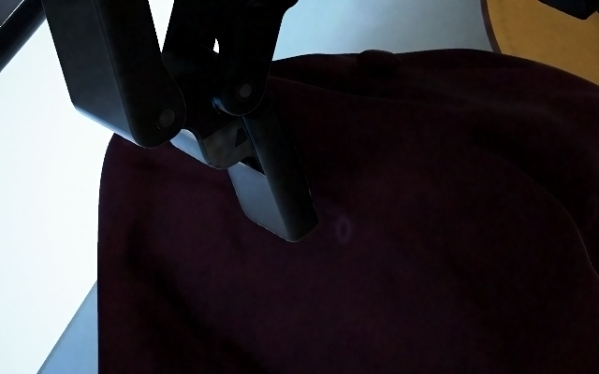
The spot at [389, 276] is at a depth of 56.8 centimetres.
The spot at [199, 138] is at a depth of 53.5 centimetres.
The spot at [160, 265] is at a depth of 61.9 centimetres.
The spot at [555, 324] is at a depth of 56.6 centimetres.
